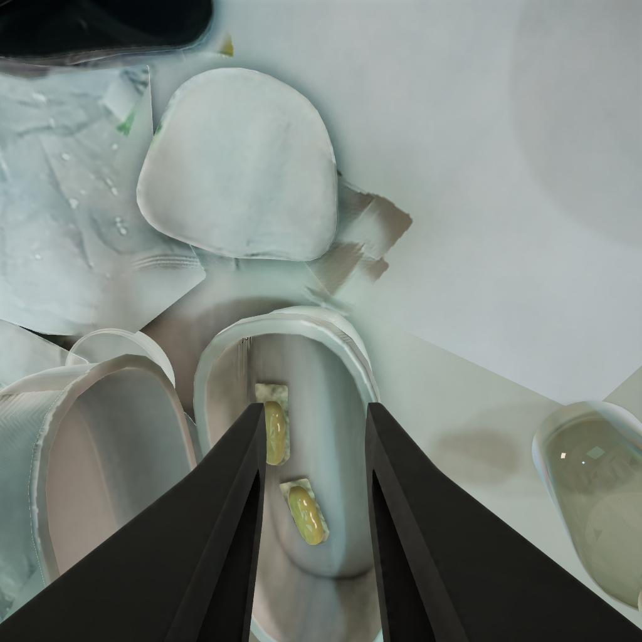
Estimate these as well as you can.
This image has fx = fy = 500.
Seen from the camera, pixel (x=345, y=592) lies at a depth of 225 millimetres.
The z-distance from the camera to the yellow pill at pixel (x=310, y=509) is 218 millimetres.
The distance from the camera to pixel (x=273, y=334) is 204 millimetres.
The distance from the yellow pill at pixel (x=310, y=509) to pixel (x=273, y=334) is 79 millimetres.
